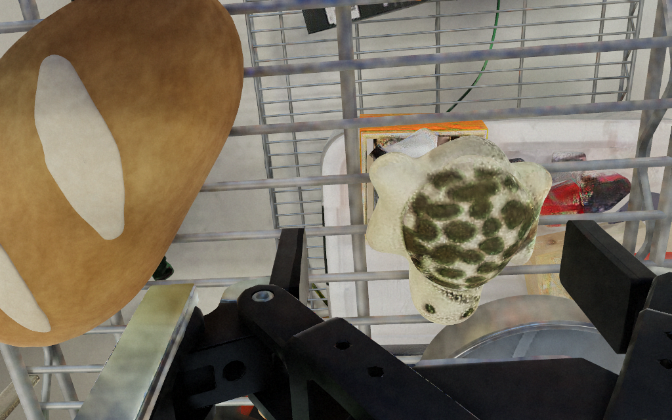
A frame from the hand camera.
Horizontal alignment with the surface at (260, 232) requires moving which way, left or right?
Answer: Left.
Is the separation between the surface at (315, 231) and the tool tip below 100 millimetres? True or false?
Answer: True.
wrist camera: gripper needs up or down to point at the surface at (443, 119)?
Answer: Up.
left/right distance from the fingertips to the surface at (443, 119)
I need it in mm. Don't use digits.
Answer: Right by six millimetres.
How far ahead of your fingertips is the surface at (443, 119), counting only the way the gripper faces? I need it in mm. Don't use digits.
Answer: Twenty millimetres.
